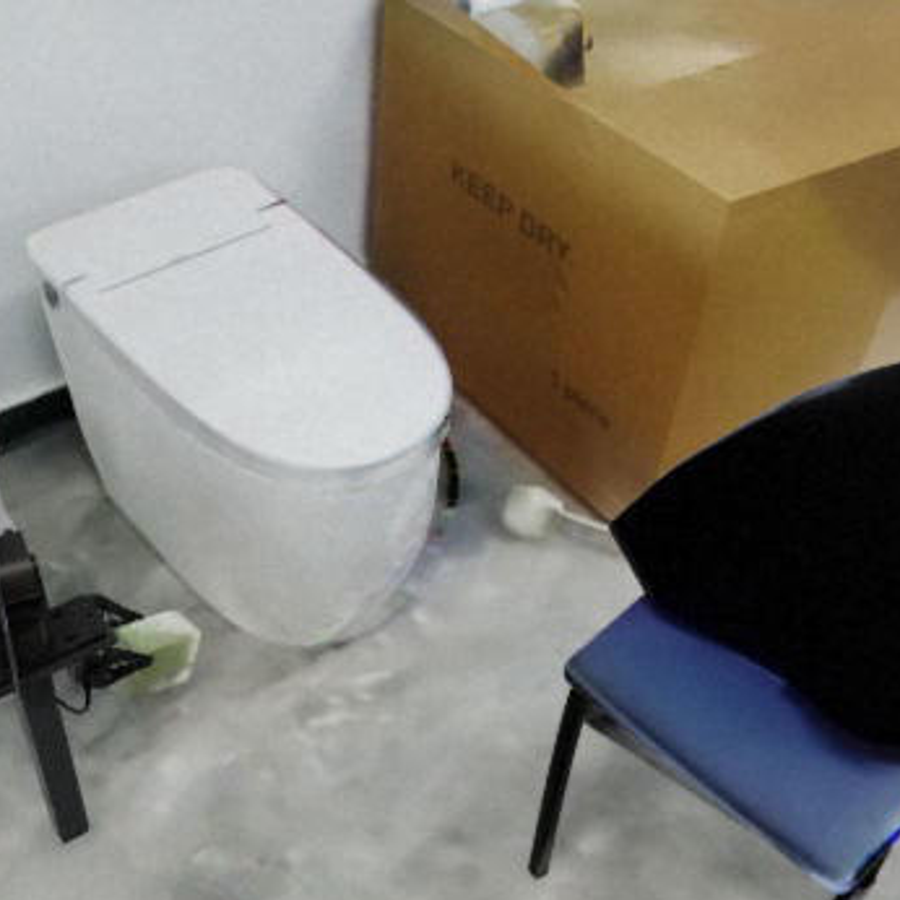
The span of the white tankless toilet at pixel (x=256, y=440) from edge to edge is 0.74 m.
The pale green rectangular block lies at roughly 1.81 m from the camera.
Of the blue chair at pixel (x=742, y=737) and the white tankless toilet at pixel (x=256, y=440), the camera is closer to the blue chair.
